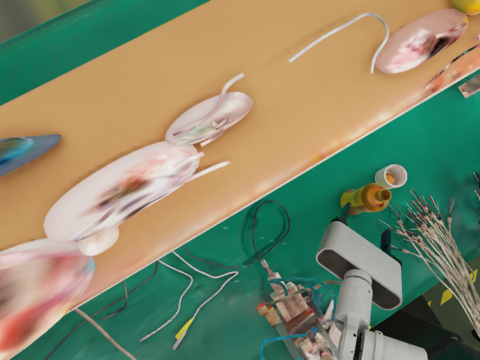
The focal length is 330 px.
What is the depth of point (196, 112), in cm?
44.8
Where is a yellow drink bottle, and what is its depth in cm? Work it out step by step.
Position in the image: (365, 201)
Opposite edges: (364, 186), (367, 212)
Apparent span = √((367 - 364)² + (212 - 186)²) = 26 px
Actual span ≈ 6.4 cm
Distance = focal length × actual span / apparent span = 330 × 6.4 / 26 = 81.2 cm
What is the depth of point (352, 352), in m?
0.439
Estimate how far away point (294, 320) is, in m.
0.768
